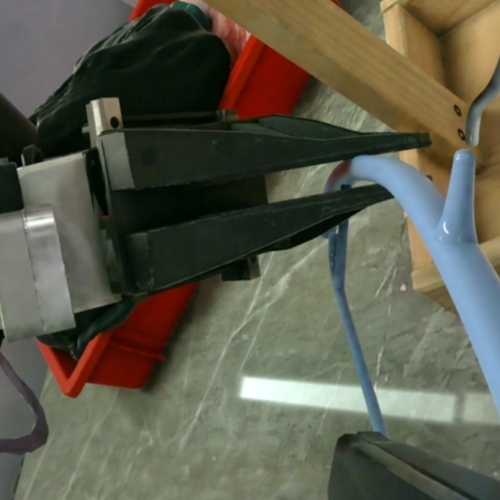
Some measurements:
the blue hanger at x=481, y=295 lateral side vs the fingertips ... Right
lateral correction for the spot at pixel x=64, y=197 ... Left
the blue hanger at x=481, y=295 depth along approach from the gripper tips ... 0.057m
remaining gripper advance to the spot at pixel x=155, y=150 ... 0.181m
